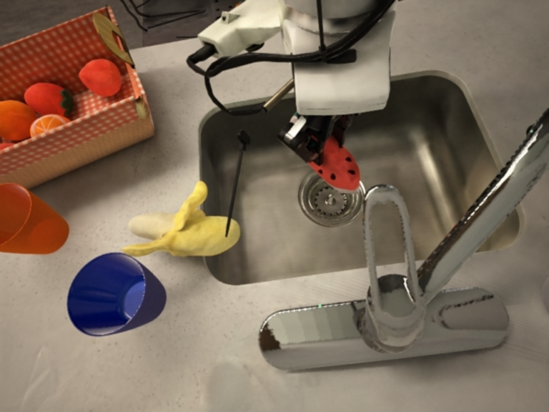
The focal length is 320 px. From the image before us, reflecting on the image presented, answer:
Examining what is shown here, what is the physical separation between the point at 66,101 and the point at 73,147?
0.110 meters

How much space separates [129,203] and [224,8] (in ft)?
1.448

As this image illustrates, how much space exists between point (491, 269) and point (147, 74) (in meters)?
0.546

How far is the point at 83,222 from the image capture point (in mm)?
416

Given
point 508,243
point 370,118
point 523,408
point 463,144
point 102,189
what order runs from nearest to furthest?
point 523,408 → point 508,243 → point 102,189 → point 463,144 → point 370,118

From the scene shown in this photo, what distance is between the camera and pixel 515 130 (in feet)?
1.323

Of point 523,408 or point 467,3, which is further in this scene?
point 467,3

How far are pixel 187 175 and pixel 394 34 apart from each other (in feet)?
1.245

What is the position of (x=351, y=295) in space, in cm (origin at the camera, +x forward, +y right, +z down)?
(34.8, 8.5, 9.8)

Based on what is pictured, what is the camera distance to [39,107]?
44.6 cm

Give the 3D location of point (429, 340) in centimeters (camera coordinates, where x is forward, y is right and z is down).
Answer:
(31.0, 15.3, 13.2)

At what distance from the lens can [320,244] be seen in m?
0.527

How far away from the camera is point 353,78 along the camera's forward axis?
212 millimetres

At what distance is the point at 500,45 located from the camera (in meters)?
0.457

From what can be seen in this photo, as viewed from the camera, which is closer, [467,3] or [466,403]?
[466,403]

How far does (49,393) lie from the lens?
342 mm

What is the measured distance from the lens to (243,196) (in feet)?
1.882
